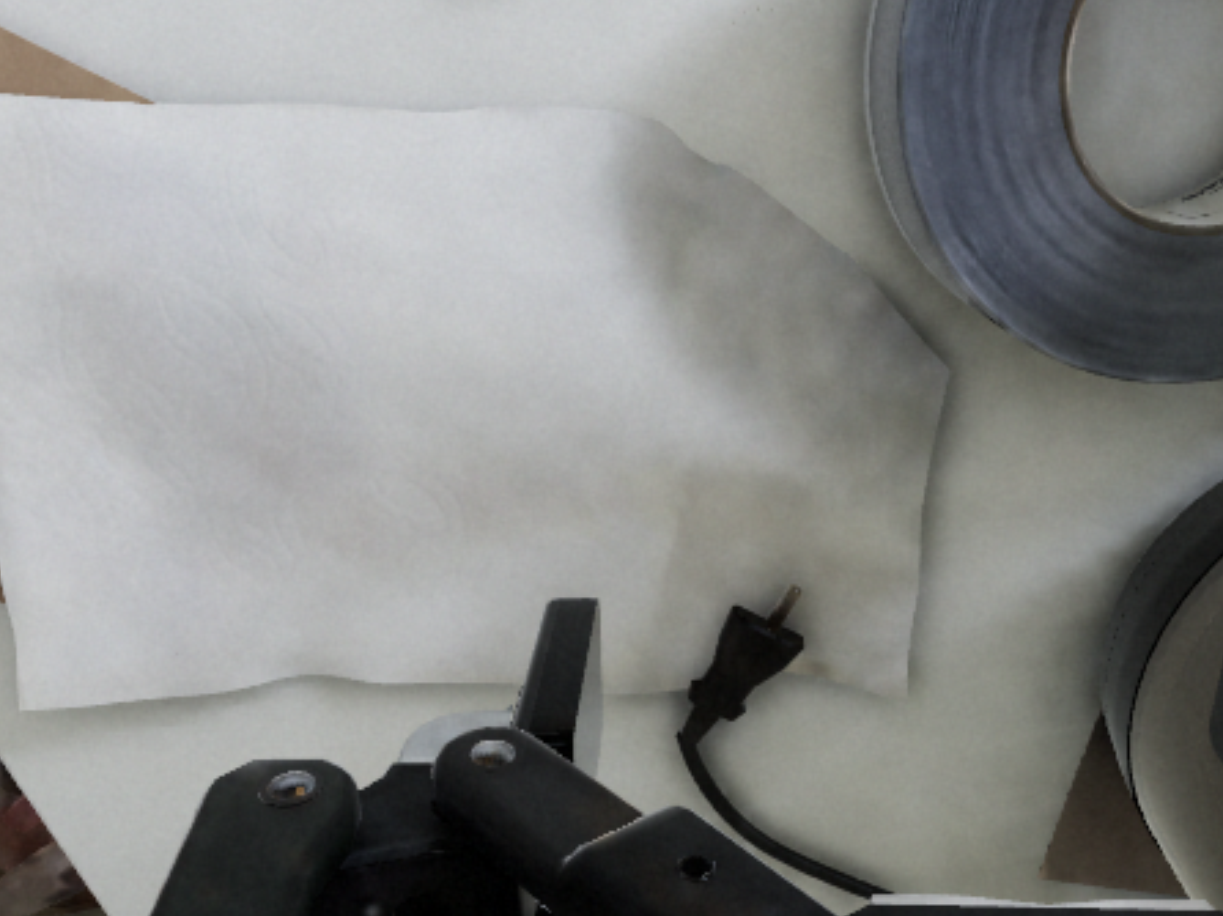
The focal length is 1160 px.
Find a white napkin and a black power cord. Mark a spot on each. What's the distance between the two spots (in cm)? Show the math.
White napkin: at (393, 283), depth ≈ 31.7 cm
Black power cord: at (741, 667), depth ≈ 36.1 cm
Offset in the image plane ≈ 14.7 cm
Depth offset = 36.1 - 31.7 = 4.4 cm
Straight-line distance = √(offset in the image plane² + depth offset²) = √(14.7² + 4.4²) = 15.3 cm
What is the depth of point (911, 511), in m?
0.348
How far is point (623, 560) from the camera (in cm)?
35.5
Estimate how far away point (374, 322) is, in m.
0.320
